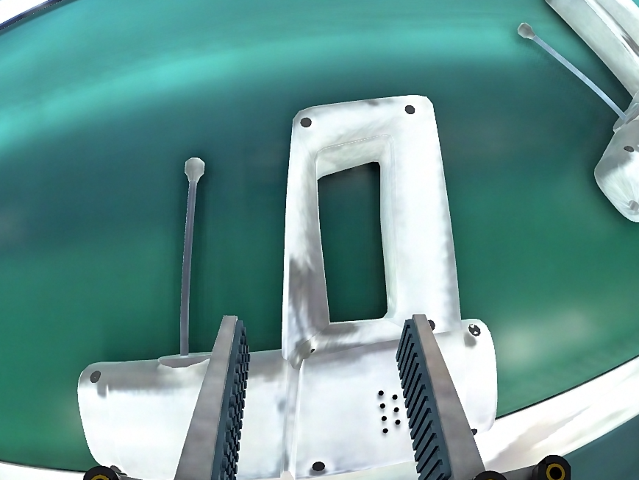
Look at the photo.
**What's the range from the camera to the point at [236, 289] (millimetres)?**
221

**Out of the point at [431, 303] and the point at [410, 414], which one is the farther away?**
point at [431, 303]

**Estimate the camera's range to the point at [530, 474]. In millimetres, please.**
78

